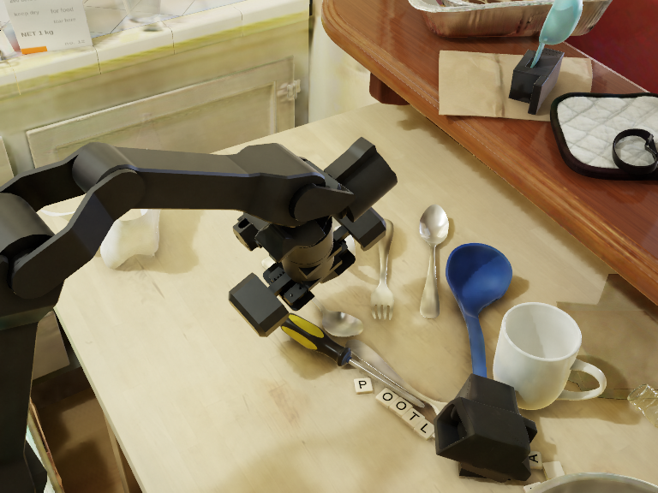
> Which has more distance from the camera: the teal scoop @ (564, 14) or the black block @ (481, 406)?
the teal scoop
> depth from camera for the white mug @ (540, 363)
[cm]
82.2 cm
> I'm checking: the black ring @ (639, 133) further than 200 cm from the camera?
no
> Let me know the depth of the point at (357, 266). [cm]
106.1 cm
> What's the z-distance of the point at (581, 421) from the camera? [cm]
88.4 cm
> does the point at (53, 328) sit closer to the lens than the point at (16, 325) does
no
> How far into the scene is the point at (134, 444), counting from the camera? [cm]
84.8 cm
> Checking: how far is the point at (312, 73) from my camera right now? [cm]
176.9 cm
